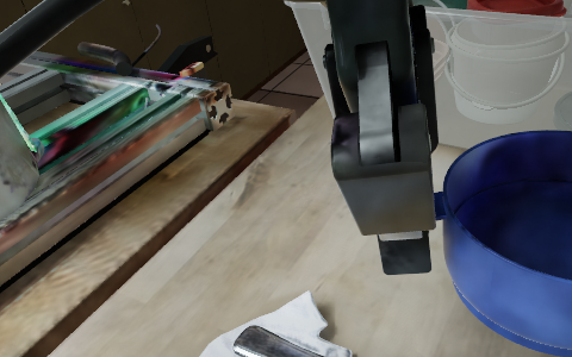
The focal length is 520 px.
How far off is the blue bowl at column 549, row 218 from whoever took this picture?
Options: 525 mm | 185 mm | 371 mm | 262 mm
262 mm
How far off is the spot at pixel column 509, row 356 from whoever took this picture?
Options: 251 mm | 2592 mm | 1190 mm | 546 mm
251 mm
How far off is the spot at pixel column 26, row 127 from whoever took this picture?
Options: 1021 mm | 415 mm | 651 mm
651 mm
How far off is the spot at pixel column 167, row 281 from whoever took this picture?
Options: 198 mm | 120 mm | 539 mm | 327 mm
327 mm
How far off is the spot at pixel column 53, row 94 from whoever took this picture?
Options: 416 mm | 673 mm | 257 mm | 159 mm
673 mm
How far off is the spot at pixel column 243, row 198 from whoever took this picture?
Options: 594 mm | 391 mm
391 mm
